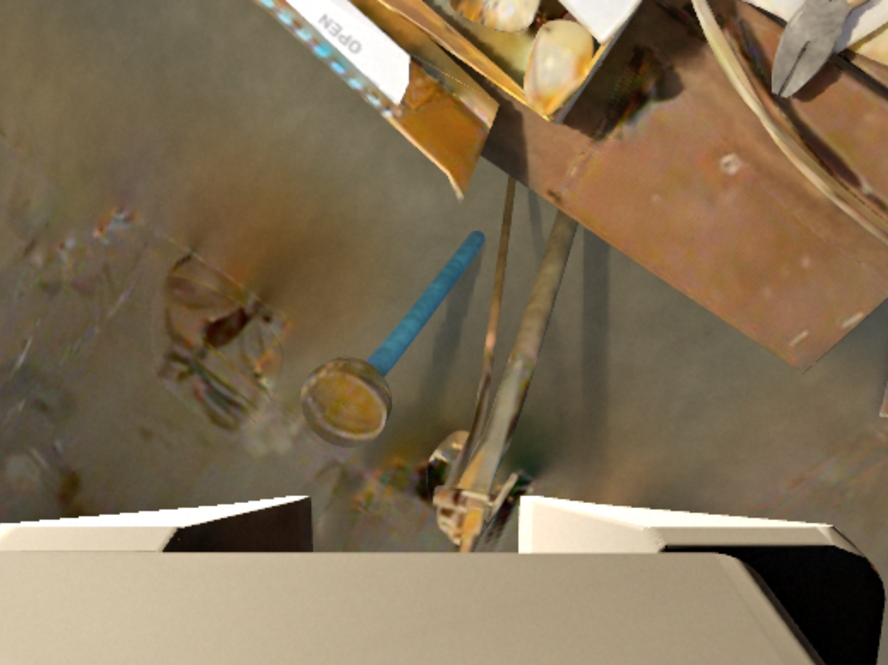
### Based on this wrist cam shot, is the spot at pixel column 532, row 0 left of where the TCP is now?
Options: No | Yes
No

### Give the horizontal offset in the image from the fingertips to the beige handled pliers.
Options: left: 195 millimetres | right: 195 millimetres
right: 195 millimetres

### From the wrist camera's point of view, how high or low is the beige handled pliers relative to the gripper's aim?
Options: up: 110 millimetres | down: 110 millimetres
up: 110 millimetres

### Relative to my gripper, is the spot at pixel column 562, row 100 on the left or the right?
Options: right | left
right

### If the hand keeps moving straight where it points, how far until the fingertips are level with the beige handled pliers?
Options: 348 millimetres | 495 millimetres | 703 millimetres
348 millimetres

